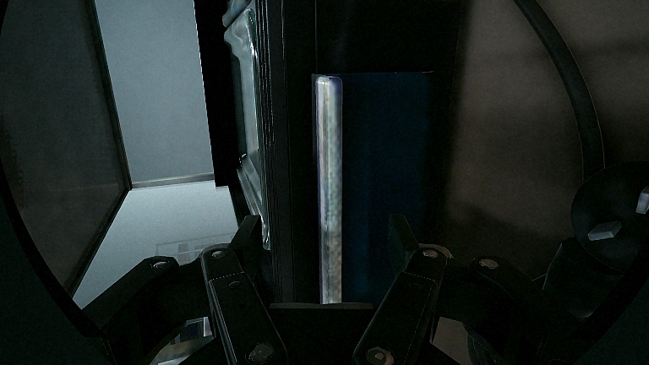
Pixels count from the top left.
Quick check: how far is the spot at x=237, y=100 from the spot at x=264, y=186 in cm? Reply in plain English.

It comes to 24 cm.

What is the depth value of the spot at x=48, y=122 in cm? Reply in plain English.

Maybe 26 cm.

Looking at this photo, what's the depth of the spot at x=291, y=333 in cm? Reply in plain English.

Looks like 9 cm.

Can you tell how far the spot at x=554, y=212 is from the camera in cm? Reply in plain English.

It's about 16 cm away.

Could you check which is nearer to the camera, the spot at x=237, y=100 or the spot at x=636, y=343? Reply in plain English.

The spot at x=636, y=343 is the nearer one.

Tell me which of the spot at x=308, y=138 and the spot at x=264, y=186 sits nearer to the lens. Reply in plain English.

I'd say the spot at x=308, y=138.

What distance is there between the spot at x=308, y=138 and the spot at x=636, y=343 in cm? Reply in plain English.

Best guess: 17 cm.

